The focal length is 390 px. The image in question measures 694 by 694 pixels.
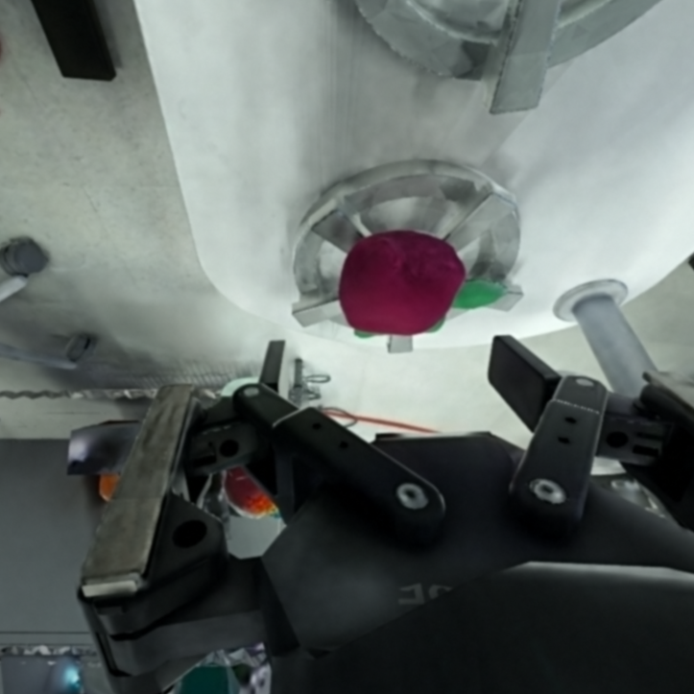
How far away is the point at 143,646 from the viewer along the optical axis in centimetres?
6.5

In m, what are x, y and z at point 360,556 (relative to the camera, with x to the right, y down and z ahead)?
(0.002, 0.036, 0.071)

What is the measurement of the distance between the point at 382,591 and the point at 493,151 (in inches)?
7.33

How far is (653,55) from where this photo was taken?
0.152 meters

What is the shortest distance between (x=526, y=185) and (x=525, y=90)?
71mm

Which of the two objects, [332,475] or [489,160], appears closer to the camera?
[332,475]

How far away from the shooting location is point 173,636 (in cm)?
6.7

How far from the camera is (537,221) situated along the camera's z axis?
0.220 meters

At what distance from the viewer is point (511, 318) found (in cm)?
29.8

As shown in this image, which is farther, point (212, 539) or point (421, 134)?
point (421, 134)

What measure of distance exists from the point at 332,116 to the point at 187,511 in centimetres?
16.0

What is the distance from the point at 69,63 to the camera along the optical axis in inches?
17.92

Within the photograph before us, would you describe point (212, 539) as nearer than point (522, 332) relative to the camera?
Yes

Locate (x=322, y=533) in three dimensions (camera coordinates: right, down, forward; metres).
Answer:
(-0.005, 0.035, 0.076)

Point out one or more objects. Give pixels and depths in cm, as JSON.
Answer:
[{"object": "pink plush beet", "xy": [373, 298], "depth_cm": 15.5}]

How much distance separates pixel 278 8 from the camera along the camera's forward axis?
0.127 metres

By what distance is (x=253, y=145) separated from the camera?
0.169m

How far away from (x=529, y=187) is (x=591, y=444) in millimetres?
156
